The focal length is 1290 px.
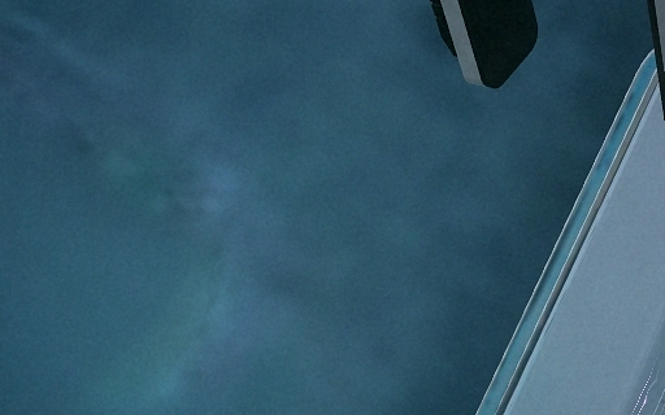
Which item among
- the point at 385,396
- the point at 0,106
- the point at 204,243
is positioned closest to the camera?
the point at 385,396

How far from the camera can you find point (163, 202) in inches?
14.09

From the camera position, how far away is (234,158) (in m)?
0.36

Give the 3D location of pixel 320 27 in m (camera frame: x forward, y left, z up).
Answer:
(0.367, 0.004, 0.051)

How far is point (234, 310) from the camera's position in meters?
0.34

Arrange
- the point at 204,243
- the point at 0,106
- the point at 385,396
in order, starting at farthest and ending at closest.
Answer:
the point at 0,106, the point at 204,243, the point at 385,396

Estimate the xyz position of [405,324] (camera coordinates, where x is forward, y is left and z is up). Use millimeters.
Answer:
(334, -19, -30)

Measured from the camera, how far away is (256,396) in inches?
13.18

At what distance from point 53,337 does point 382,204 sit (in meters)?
0.10

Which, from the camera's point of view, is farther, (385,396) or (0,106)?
(0,106)

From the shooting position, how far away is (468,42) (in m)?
0.29

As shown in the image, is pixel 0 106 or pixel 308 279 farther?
pixel 0 106

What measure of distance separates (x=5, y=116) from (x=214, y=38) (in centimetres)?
6.6

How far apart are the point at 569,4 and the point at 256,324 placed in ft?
0.40

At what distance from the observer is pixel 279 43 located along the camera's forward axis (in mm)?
368

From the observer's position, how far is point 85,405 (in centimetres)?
34.3

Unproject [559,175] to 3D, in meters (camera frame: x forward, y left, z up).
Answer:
(0.340, -0.060, 0.008)

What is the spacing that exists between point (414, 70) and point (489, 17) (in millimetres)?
72

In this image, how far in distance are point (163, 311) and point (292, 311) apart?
0.04 metres

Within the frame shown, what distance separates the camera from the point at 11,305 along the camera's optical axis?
1.168 ft

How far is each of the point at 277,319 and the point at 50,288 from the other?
0.215 feet

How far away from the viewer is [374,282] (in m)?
0.34
